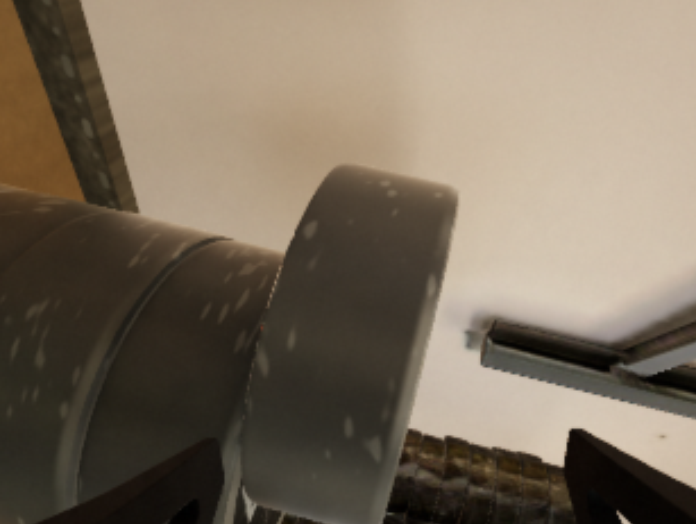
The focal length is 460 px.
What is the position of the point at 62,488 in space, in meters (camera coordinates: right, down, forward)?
(-0.089, 0.074, 0.154)

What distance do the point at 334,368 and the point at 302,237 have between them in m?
0.042

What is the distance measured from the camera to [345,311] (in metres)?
0.136

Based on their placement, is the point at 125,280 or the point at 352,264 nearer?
the point at 352,264

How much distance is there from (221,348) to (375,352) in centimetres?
5.7

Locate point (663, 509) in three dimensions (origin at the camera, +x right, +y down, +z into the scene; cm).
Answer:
(5.2, 4.1, 6.7)

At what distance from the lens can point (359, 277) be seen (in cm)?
13.9

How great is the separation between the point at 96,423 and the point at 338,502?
81 millimetres

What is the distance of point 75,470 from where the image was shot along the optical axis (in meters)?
0.155

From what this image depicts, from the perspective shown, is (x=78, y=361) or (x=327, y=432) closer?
(x=327, y=432)

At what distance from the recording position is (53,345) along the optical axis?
0.525 ft

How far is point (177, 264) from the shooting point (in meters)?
0.188

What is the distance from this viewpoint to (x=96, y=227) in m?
0.198

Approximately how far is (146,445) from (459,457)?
0.257 meters

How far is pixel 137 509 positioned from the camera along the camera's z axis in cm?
8.5

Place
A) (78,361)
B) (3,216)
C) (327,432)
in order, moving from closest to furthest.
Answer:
(327,432) < (78,361) < (3,216)

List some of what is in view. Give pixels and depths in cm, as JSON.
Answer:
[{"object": "grey duct tape roll", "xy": [329, 332], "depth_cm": 13.5}]

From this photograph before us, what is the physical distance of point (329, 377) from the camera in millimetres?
133
